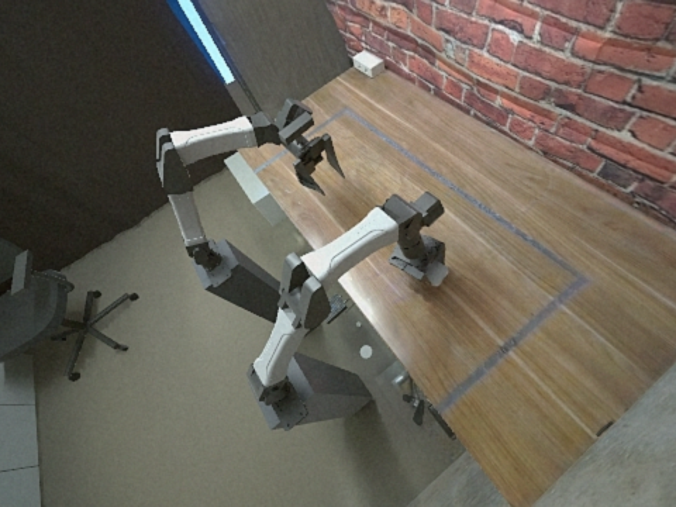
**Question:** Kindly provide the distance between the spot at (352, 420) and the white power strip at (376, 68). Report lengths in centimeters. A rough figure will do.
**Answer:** 166 cm

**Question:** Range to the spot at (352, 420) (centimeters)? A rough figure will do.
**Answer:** 148 cm

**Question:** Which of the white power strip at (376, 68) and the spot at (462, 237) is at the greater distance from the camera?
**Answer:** the white power strip at (376, 68)

